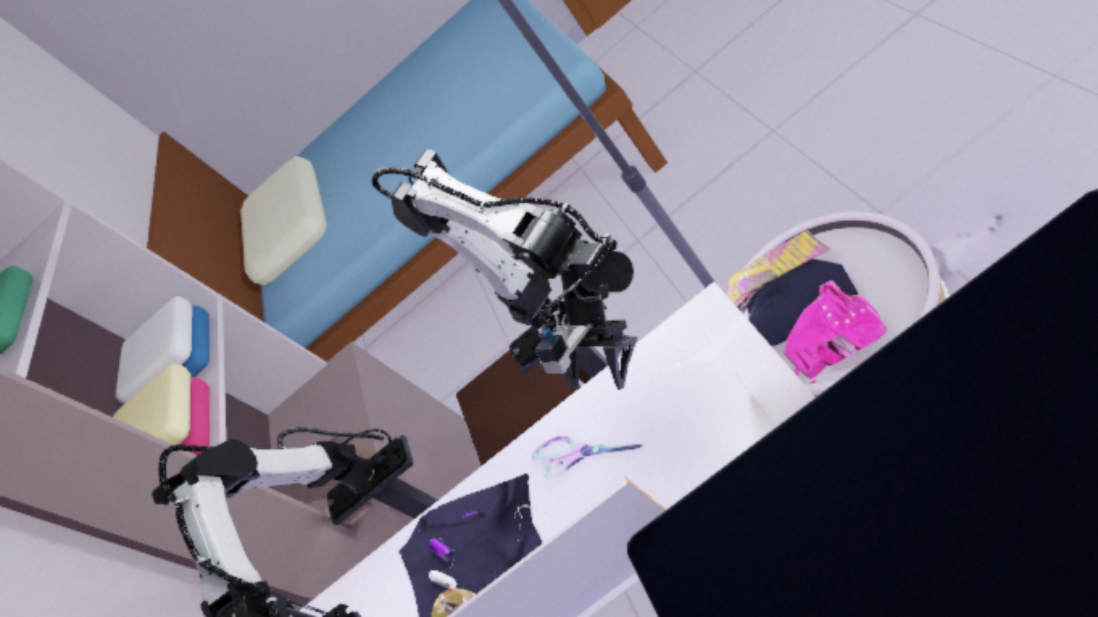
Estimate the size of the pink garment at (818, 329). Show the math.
Real span ≈ 17.1 cm
Edge pixels: (783, 351), (868, 301)
Span in pixels = sqrt((868 - 783)^2 + (351 - 301)^2) = 99 px
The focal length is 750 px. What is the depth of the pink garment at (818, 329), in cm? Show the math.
Depth = focal length * real span / span in pixels = 750 * 17.1 / 99 = 129.5 cm
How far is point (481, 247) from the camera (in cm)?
125.1
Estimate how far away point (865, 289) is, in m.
1.381
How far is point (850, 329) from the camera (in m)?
1.296
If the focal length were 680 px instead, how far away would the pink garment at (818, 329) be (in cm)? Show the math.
Depth = focal length * real span / span in pixels = 680 * 17.1 / 99 = 117.5 cm
